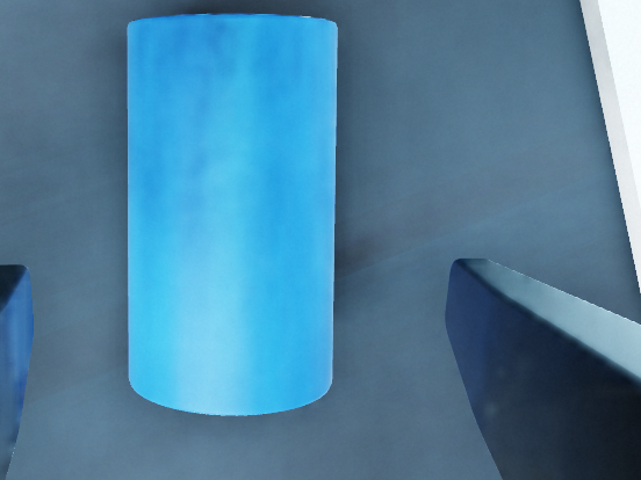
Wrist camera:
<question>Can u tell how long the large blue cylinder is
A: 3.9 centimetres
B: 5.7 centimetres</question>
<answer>B: 5.7 centimetres</answer>
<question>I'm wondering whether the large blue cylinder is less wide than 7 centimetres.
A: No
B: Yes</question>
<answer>B: Yes</answer>
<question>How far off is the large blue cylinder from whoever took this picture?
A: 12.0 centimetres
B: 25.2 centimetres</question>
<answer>A: 12.0 centimetres</answer>
